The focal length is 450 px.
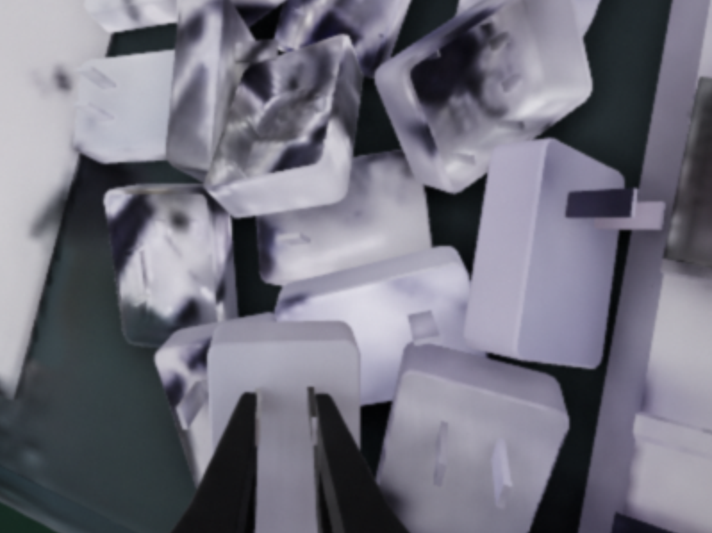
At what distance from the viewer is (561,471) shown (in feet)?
0.476

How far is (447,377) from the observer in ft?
0.379

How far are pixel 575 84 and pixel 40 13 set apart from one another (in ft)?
0.695

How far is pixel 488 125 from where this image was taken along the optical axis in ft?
0.460

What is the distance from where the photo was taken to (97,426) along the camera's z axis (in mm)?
161

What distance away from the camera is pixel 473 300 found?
0.122 m

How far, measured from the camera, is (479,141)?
0.461ft

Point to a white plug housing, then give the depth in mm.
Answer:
(473, 419), 117 mm

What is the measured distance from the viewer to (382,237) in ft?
0.455

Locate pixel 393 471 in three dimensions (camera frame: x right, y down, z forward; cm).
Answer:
(0.8, 5.3, 12.7)

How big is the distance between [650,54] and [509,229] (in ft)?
0.264

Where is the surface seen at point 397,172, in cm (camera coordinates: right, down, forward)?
(1.1, -2.9, 13.9)

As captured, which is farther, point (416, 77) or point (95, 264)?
point (95, 264)

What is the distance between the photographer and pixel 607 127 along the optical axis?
0.149m

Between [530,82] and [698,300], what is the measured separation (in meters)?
0.072

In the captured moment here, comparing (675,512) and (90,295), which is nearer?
(675,512)

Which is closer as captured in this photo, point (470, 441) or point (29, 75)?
point (470, 441)

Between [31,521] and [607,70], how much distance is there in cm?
128.8
